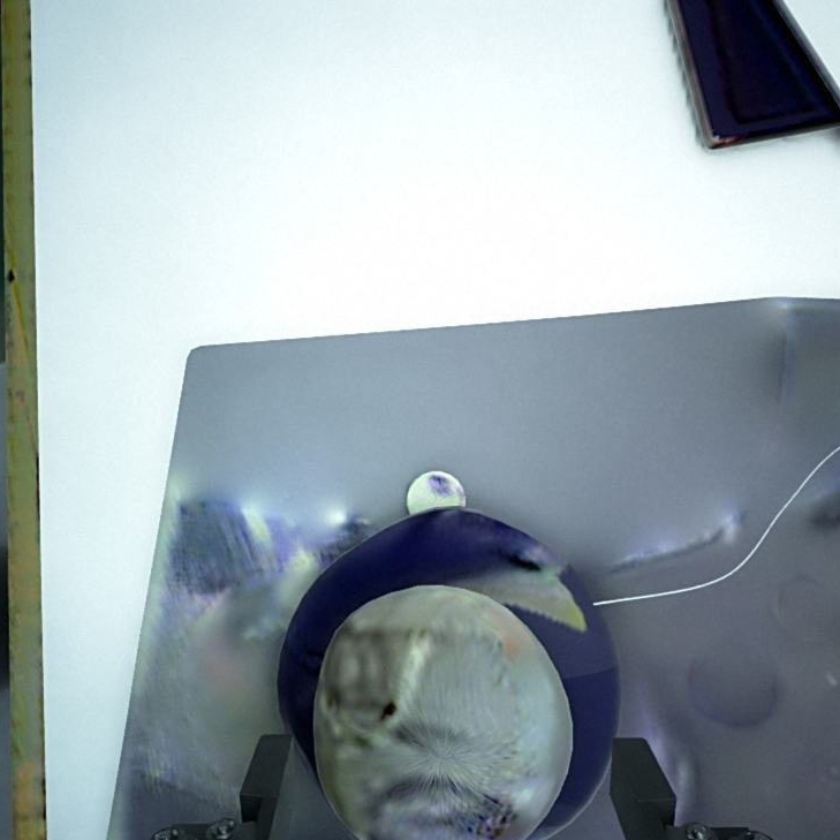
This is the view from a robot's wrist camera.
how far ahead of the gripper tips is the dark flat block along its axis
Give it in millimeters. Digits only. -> 164
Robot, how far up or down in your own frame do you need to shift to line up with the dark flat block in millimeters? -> up 168
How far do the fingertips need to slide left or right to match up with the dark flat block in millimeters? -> right 115
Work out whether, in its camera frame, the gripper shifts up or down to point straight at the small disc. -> up
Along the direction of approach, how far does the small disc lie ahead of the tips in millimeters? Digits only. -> 106
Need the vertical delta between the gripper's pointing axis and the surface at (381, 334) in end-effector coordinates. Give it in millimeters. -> up 79
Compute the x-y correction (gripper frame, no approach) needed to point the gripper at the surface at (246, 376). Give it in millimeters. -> left 69 and up 65
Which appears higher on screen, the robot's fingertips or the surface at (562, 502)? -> The surface at (562, 502)
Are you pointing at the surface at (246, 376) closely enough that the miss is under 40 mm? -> No
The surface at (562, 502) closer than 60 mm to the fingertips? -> No
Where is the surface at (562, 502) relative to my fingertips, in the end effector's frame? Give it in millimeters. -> right 44, up 24 and forward 109
